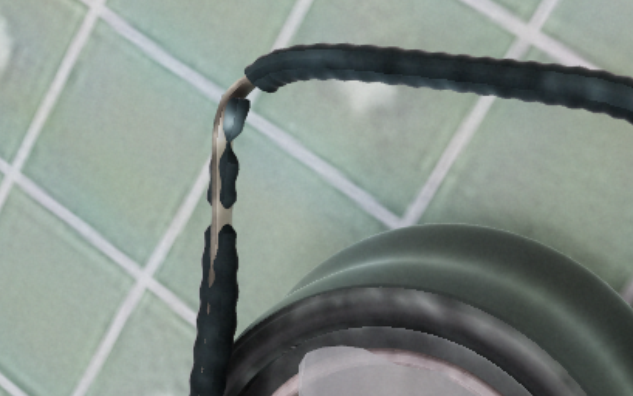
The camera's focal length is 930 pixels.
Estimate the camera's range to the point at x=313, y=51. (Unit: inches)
5.6 in.

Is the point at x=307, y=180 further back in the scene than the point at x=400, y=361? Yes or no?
Yes.

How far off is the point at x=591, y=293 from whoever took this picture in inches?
6.7 in.

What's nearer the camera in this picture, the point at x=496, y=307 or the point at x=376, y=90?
The point at x=496, y=307.

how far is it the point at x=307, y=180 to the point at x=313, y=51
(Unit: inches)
3.1 in.

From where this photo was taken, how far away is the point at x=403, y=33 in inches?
8.3 in.

